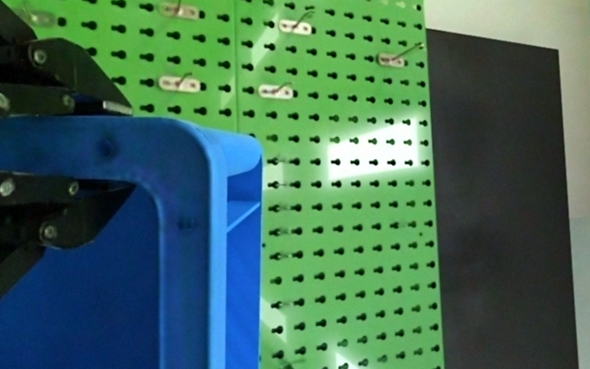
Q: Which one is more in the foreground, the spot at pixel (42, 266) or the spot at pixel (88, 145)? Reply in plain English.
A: That's the spot at pixel (88, 145).
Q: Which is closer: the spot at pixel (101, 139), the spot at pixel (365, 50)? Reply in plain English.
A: The spot at pixel (101, 139).
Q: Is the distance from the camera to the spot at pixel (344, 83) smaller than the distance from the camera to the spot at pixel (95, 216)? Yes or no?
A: No
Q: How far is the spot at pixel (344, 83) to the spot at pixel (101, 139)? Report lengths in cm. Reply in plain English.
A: Around 80.9 cm.
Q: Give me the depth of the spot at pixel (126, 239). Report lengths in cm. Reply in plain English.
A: The camera is 22.9 cm from the spot at pixel (126, 239).
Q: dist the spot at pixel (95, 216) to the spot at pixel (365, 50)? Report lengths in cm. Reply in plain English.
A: Estimated: 87.7 cm.
